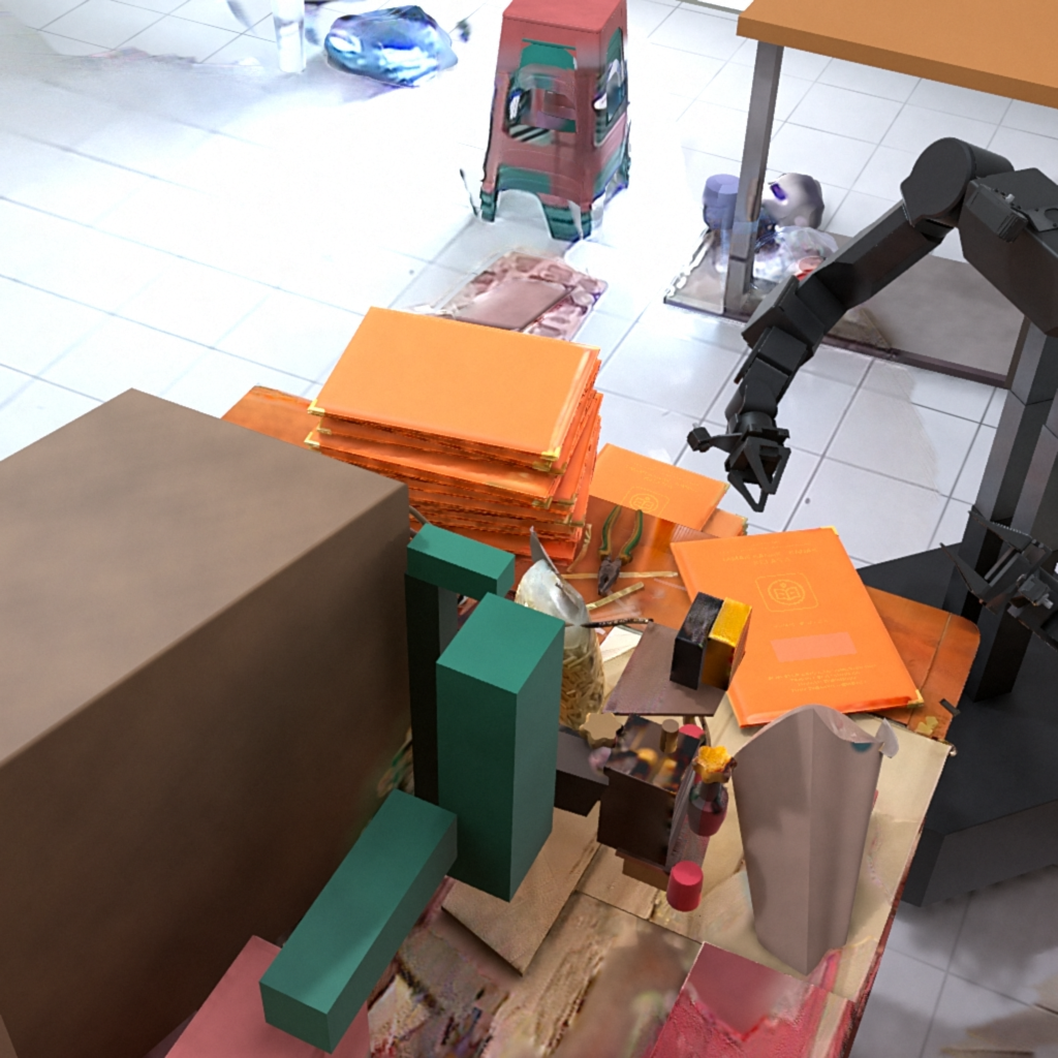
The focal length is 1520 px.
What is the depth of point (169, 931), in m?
1.488
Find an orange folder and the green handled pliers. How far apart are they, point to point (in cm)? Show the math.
Orange folder: at (443, 382), depth ≈ 207.1 cm
Green handled pliers: at (612, 574), depth ≈ 209.1 cm
Gap in the image plane ≈ 34.9 cm
Depth gap = 209.1 - 207.1 = 2.0 cm
Distance = √(gap in the image plane² + depth gap²) = √(34.9² + 2.0²) = 35.0 cm
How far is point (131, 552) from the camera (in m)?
1.366
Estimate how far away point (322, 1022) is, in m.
1.335
